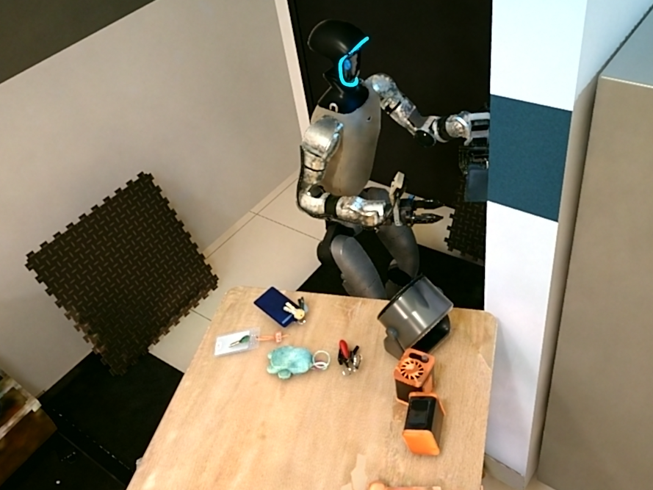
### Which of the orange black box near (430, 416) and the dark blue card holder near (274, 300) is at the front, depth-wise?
Of the two, the orange black box near (430, 416) and the dark blue card holder near (274, 300), the one nearest the camera is the orange black box.

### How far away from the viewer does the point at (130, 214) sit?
The depth of the point at (130, 214) is 8.3 ft.

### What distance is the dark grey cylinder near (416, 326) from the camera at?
The dark grey cylinder near (416, 326) is at a depth of 4.5 ft.

